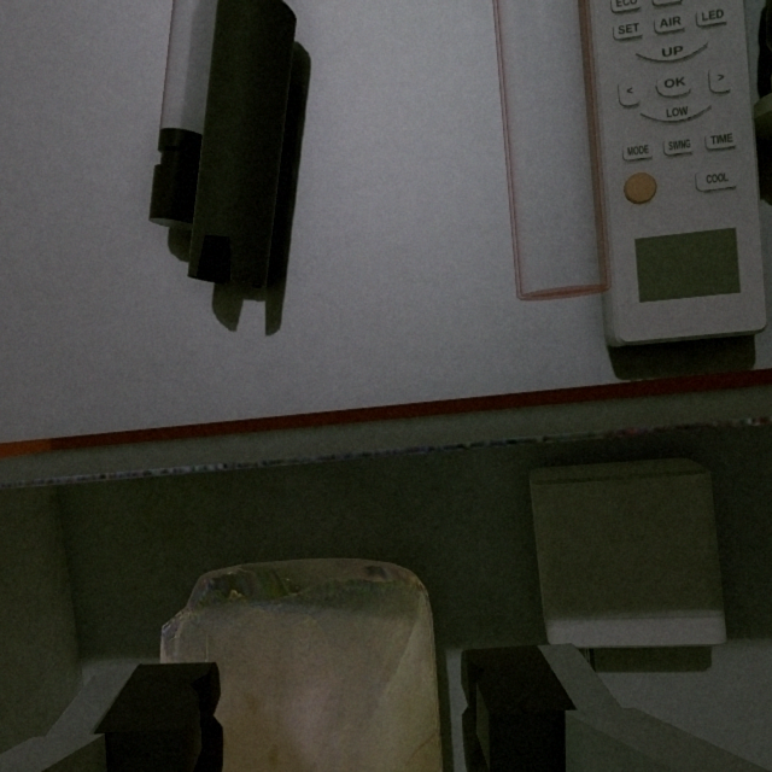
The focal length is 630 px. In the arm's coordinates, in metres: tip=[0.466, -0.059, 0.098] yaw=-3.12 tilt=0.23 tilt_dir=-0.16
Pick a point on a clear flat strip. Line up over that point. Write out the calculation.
Clear flat strip: pixel (557, 252)
Spot straight below the gripper: (439, 481)
Offset right in the picture: about 0.041 m
Offset up in the picture: about 0.076 m
Picture right, in the arm's axes = (cos(yaw), sin(yaw)) = (cos(-3.12), sin(-3.12)) = (-1.000, -0.022)
Picture up, in the arm's axes = (-sin(yaw), cos(yaw)) = (0.022, -1.000)
Move = offset right * picture right + offset up * picture up = 0.041 * (-1.000, -0.022) + 0.076 * (0.022, -1.000) = (-0.039, -0.077) m
Goal = tip + move = (0.466, -0.059) + (-0.039, -0.077) = (0.427, -0.136) m
Distance to move = sqrt((-0.039)^2 + (-0.077)^2) = 0.086 m
Lined up already (within 0.02 m)? 0.086 >= 0.02, so no
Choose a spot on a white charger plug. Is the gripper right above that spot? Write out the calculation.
White charger plug: pixel (595, 582)
Spot straight below the gripper: (439, 481)
Offset right in the picture: about 0.052 m
Offset up in the picture: about -0.026 m
Picture right, in the arm's axes = (cos(yaw), sin(yaw)) = (cos(-3.12), sin(-3.12)) = (-1.000, -0.022)
Picture up, in the arm's axes = (-sin(yaw), cos(yaw)) = (0.022, -1.000)
Move = offset right * picture right + offset up * picture up = 0.052 * (-1.000, -0.022) + (-0.026) * (0.022, -1.000) = (-0.053, 0.025) m
Goal = tip + move = (0.466, -0.059) + (-0.053, 0.025) = (0.413, -0.034) m
Distance to move = sqrt((-0.053)^2 + 0.025^2) = 0.059 m
Lined up (within 0.02 m)? 0.059 >= 0.02, so no
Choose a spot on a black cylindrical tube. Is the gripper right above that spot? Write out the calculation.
Black cylindrical tube: pixel (256, 120)
Spot straight below the gripper: (439, 481)
Offset right in the picture: about -0.049 m
Offset up in the picture: about 0.124 m
Picture right, in the arm's axes = (cos(yaw), sin(yaw)) = (cos(-3.12), sin(-3.12)) = (-1.000, -0.022)
Picture up, in the arm's axes = (-sin(yaw), cos(yaw)) = (0.022, -1.000)
Move = offset right * picture right + offset up * picture up = -0.049 * (-1.000, -0.022) + 0.124 * (0.022, -1.000) = (0.052, -0.123) m
Goal = tip + move = (0.466, -0.059) + (0.052, -0.123) = (0.518, -0.182) m
Distance to move = sqrt(0.052^2 + (-0.123)^2) = 0.134 m
Lined up (within 0.02 m)? 0.134 >= 0.02, so no
